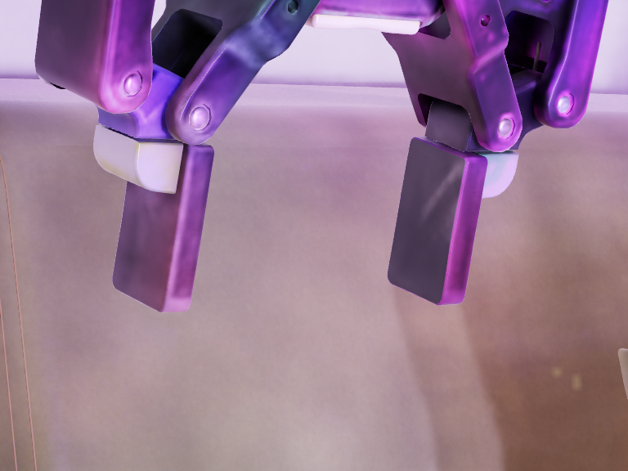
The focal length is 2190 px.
- the point at (415, 44) distance from lens: 51 cm
- range to the point at (171, 164): 46 cm
- more distant of the point at (302, 86) / the point at (181, 85): the point at (302, 86)
